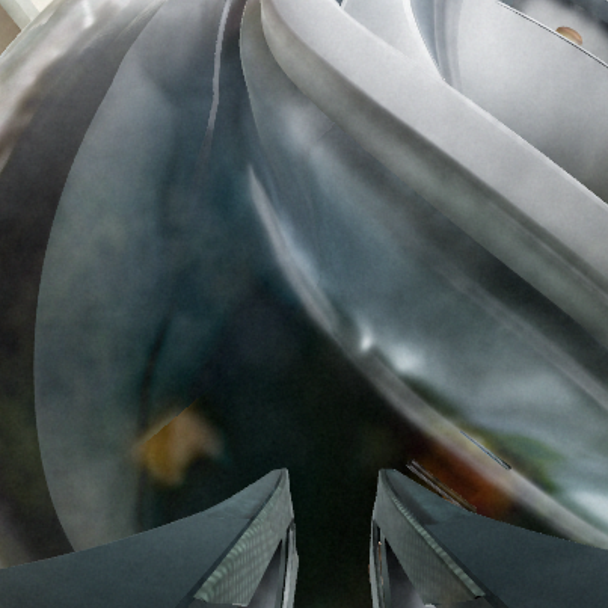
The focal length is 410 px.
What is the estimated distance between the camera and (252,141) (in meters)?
0.099

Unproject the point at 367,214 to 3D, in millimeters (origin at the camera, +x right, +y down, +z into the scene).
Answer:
(10, -15, 65)

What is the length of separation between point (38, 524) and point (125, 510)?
0.090ft

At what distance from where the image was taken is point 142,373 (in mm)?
106

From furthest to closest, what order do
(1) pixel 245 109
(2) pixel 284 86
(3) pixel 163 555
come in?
(1) pixel 245 109 → (2) pixel 284 86 → (3) pixel 163 555

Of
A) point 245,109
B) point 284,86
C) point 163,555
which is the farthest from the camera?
point 245,109

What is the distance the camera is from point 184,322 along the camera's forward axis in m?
0.109

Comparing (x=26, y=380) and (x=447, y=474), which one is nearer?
(x=26, y=380)

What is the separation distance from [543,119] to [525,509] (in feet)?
0.421

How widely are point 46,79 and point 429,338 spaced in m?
0.105

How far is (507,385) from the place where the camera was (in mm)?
70

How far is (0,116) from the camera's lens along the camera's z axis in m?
0.067

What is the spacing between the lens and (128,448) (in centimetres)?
10.5

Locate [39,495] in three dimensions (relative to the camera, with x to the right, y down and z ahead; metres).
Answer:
(-0.070, 0.052, 0.084)

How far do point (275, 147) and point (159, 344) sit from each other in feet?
0.203

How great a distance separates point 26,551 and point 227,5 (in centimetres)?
16.1

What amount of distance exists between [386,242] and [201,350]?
2.63 inches

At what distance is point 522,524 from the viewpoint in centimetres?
10.1

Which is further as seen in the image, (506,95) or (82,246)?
(506,95)

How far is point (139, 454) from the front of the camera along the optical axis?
4.19 inches

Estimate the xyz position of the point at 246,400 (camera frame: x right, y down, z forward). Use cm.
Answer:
(-1.7, 2.8, 11.5)

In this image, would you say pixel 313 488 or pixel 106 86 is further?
pixel 313 488

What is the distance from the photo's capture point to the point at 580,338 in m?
0.052
